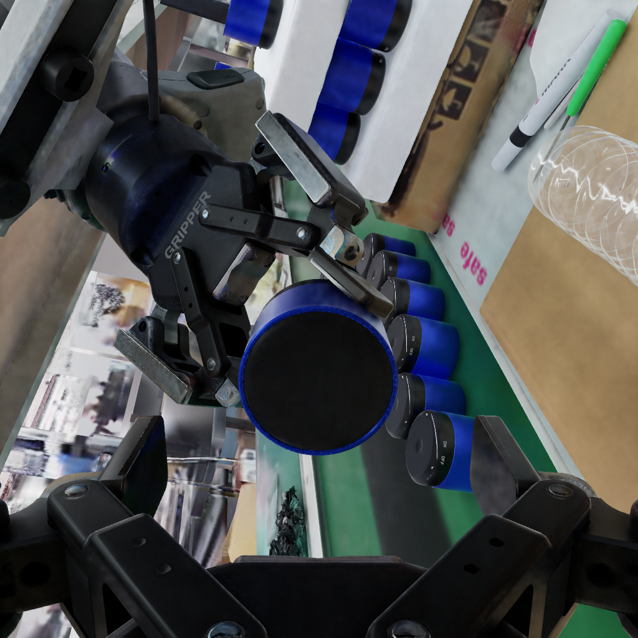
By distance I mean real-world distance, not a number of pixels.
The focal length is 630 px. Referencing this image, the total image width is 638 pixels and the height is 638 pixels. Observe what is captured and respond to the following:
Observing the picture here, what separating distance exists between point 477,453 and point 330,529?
0.694m

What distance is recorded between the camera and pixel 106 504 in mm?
123

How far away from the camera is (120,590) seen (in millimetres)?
98

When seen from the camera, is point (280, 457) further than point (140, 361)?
Yes

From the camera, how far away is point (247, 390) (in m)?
0.233

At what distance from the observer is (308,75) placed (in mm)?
559

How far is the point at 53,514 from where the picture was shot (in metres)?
0.122

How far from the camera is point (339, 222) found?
0.268 meters

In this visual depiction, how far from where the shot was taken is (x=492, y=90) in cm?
57.0

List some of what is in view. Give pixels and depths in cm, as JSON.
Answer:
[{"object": "blue speaker", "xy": [296, 367], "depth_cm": 23.0}, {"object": "green handled awl", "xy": [589, 73], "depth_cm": 42.6}, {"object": "blue cylinder", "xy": [354, 76], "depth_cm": 56.9}]

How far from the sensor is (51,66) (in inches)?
10.46

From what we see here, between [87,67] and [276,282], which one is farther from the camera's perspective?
[276,282]

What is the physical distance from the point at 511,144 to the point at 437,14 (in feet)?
0.414

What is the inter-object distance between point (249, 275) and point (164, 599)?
0.215m

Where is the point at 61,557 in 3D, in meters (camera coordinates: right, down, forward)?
(-0.051, 0.047, 0.124)

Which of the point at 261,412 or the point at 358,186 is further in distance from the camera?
the point at 358,186

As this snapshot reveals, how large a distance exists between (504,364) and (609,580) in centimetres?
35.9

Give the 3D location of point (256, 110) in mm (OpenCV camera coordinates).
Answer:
(-38, -126, 379)
